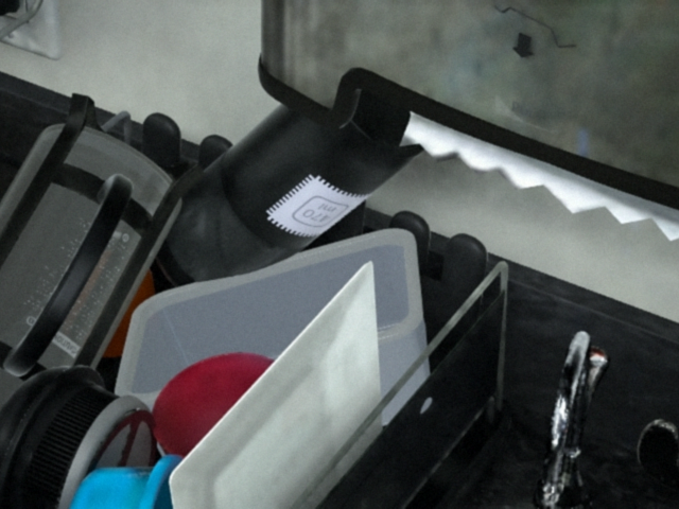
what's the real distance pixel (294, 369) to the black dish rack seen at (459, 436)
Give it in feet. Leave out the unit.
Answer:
0.7
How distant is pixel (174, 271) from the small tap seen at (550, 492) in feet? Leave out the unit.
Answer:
0.9
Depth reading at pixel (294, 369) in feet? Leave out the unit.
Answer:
3.3
